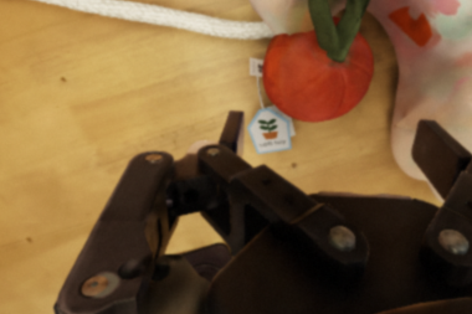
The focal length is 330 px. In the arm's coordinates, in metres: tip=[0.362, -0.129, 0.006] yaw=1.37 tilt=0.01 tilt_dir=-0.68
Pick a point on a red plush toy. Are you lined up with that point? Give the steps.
Red plush toy: at (339, 58)
Spot straight below the gripper: (316, 91)
Gap right in the image ≈ 0.013 m
Gap up in the image ≈ 0.023 m
Image right, in the arm's axes = (cos(yaw), sin(yaw)) = (cos(1.37), sin(1.37)) = (0.199, 0.980)
Image up, in the arm's axes = (-sin(yaw), cos(yaw)) = (-0.980, 0.199)
Move = gap right · image right + gap up · image up = 0.013 · (0.199, 0.980) + 0.023 · (-0.980, 0.199) = (-0.020, 0.017) m
Target = tip + move = (0.362, -0.129) + (-0.020, 0.017) = (0.342, -0.112) m
Length of the move = √((-0.020)² + 0.017²) = 0.026 m
Lined up (within 0.02 m)? 0.026 ≥ 0.02, so no
